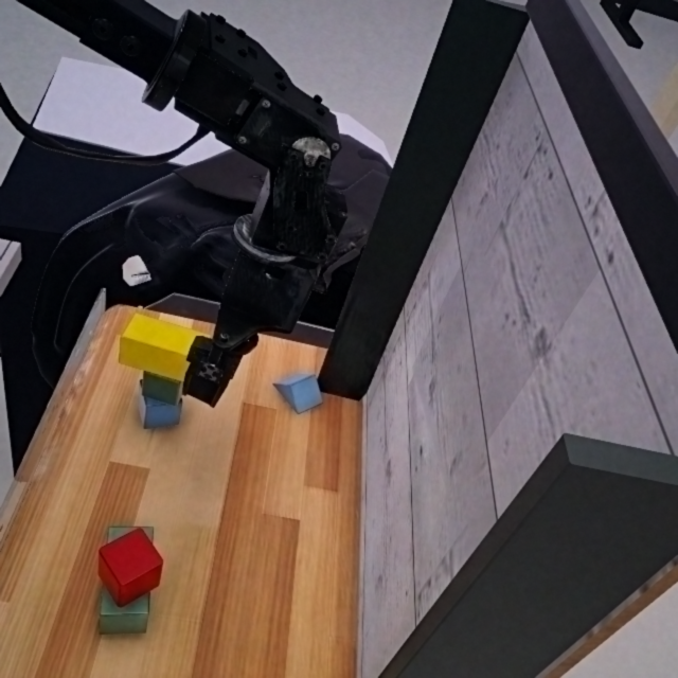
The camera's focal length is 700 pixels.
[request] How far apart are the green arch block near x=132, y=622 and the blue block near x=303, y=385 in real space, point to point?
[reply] ~0.244 m.
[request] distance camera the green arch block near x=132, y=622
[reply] ~0.435 m.
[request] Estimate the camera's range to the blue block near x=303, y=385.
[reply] ~0.613 m.
